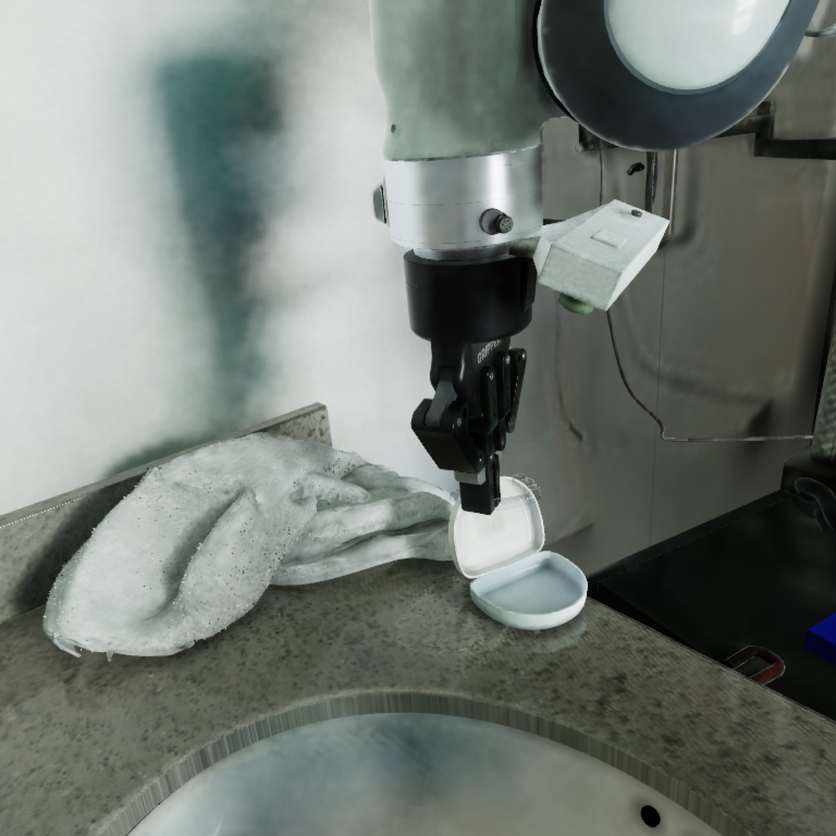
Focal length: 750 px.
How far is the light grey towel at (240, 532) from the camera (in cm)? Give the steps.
Actual size ≈ 30.5 cm
Edges: (45, 598), (408, 476)
Size in pixels = √((408 − 45)² + (598 − 476)²) = 383 px
Depth = focal length × actual size ÷ size in pixels = 750 × 30.5 ÷ 383 = 59.7 cm
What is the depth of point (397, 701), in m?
0.47
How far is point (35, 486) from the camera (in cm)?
58.2
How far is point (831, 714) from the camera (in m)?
0.55
